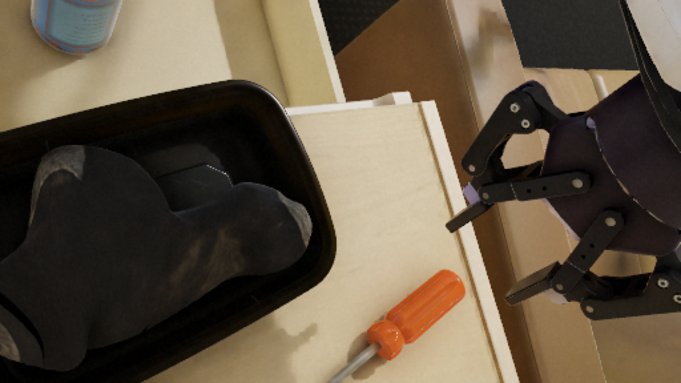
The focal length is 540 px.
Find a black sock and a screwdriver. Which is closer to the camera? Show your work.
Black sock: pixel (109, 277), depth ≈ 25.7 cm
Screwdriver: pixel (438, 291), depth ≈ 42.2 cm
Compare the depths: 25.7 < 42.2
Closer to the camera: black sock
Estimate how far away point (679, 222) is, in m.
0.234
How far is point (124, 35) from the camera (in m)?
0.568
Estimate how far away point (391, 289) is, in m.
0.440
